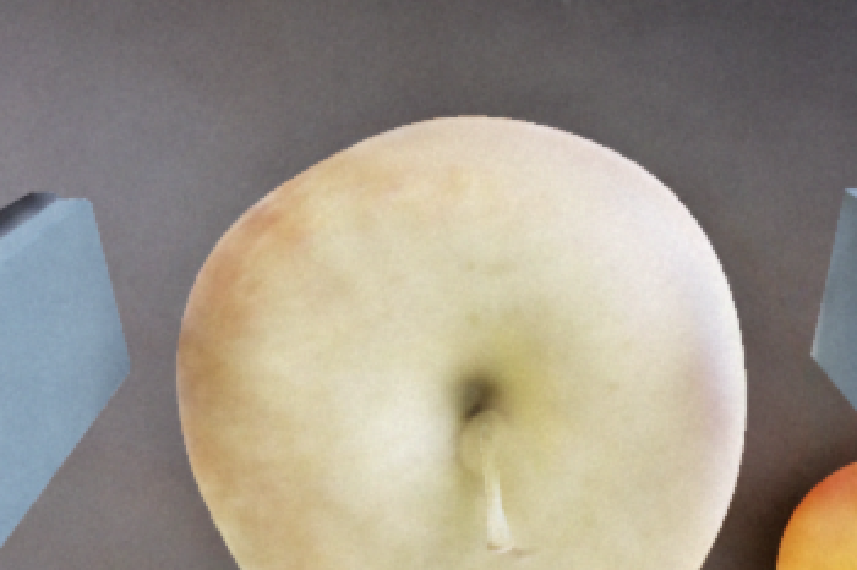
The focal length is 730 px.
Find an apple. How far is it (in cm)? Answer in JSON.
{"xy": [537, 468], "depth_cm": 8.0}
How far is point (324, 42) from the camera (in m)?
0.152
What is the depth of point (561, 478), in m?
0.078
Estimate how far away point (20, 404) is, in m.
0.064
